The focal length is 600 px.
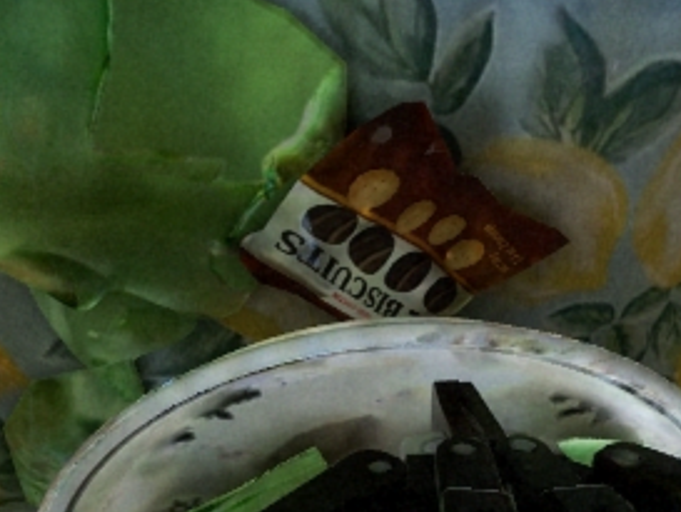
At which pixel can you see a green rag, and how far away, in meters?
(115, 183), 0.210 meters

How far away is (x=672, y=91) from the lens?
0.233 meters

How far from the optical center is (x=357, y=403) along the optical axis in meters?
0.285

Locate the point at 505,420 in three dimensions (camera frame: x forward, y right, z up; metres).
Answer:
(0.295, 0.083, -0.086)

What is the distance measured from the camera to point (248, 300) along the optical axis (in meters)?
0.266

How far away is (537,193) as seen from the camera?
0.249m

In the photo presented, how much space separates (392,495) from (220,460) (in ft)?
0.690

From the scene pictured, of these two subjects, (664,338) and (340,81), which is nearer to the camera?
(340,81)

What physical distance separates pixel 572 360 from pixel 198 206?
145 millimetres

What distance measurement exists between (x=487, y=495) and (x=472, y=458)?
0.79 inches

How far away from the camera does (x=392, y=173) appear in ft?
0.730

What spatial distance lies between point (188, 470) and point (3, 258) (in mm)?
140

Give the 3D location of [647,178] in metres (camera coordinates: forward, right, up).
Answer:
(0.248, 0.123, 0.028)

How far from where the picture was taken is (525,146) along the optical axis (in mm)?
239

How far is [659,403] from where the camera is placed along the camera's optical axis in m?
0.216

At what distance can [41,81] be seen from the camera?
0.190m
